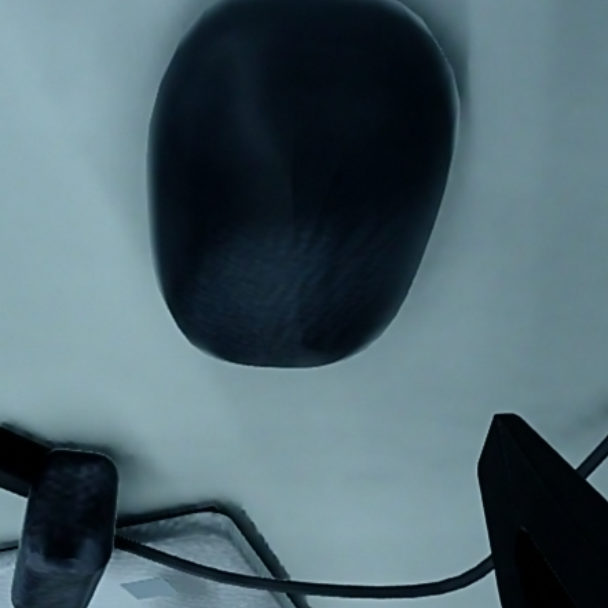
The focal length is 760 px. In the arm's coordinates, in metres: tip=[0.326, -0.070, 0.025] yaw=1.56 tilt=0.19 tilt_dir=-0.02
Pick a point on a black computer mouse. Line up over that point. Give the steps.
Black computer mouse: at (319, 145)
Going straight down, the gripper lands at: (188, 217)
Error right in the image: about 0.022 m
Error up in the image: about 0.021 m
Image right, in the arm's axes = (cos(yaw), sin(yaw)) = (cos(1.56), sin(1.56)) = (0.011, 1.000)
Image up, in the arm's axes = (-sin(yaw), cos(yaw)) = (-1.000, 0.011)
Move = error right * image right + error up * image up = 0.022 * (0.011, 1.000) + 0.021 * (-1.000, 0.011) = (-0.021, 0.022) m
Goal = tip + move = (0.326, -0.070) + (-0.021, 0.022) = (0.305, -0.048) m
Length of the move = sqrt((-0.021)^2 + 0.022^2) = 0.030 m
Already lined up (within 0.02 m)? 0.030 >= 0.02, so no
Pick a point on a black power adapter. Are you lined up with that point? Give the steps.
Black power adapter: at (79, 515)
Going straight down, the gripper lands at: (188, 217)
Error right in the image: about -0.039 m
Error up in the image: about -0.138 m
Image right, in the arm's axes = (cos(yaw), sin(yaw)) = (cos(1.56), sin(1.56)) = (0.011, 1.000)
Image up, in the arm's axes = (-sin(yaw), cos(yaw)) = (-1.000, 0.011)
Move = error right * image right + error up * image up = -0.039 * (0.011, 1.000) + (-0.138) * (-1.000, 0.011) = (0.138, -0.041) m
Goal = tip + move = (0.326, -0.070) + (0.138, -0.041) = (0.464, -0.111) m
Length of the move = sqrt(0.138^2 + (-0.041)^2) = 0.144 m
Lined up (within 0.02 m)? 0.144 >= 0.02, so no
